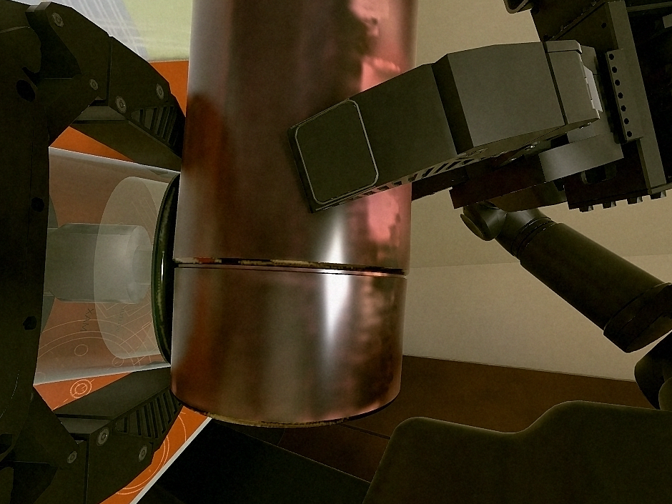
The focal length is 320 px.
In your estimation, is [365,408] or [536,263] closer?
[365,408]

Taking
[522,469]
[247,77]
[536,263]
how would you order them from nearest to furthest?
[247,77]
[522,469]
[536,263]

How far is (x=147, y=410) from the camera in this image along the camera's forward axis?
0.405ft

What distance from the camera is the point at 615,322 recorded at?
0.379 meters

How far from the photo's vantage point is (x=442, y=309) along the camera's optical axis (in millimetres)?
1260

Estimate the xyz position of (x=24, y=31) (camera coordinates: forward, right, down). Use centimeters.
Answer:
(7.8, -7.9, -5.6)

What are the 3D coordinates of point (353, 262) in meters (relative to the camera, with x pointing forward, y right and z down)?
(0.106, 0.006, 0.004)

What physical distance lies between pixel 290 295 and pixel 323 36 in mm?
88

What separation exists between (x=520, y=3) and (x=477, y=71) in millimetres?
159

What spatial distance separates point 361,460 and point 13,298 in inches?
49.23

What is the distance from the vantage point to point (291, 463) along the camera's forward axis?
0.556 metres

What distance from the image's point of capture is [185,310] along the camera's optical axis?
0.367 feet

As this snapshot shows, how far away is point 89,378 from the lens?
0.858 feet

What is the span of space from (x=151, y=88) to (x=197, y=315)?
0.305ft

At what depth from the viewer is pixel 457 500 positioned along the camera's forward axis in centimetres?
27.1

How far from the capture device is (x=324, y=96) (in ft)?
0.351

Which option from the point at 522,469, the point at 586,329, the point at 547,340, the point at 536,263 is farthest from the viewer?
the point at 547,340

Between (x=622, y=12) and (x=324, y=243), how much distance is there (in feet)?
0.608

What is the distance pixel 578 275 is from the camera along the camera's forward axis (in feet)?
1.370

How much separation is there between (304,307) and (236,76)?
0.082 metres

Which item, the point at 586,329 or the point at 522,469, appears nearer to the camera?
the point at 522,469

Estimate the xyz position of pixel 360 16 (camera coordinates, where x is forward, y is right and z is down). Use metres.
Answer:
(0.114, 0.008, -0.083)

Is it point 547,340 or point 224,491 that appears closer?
point 224,491
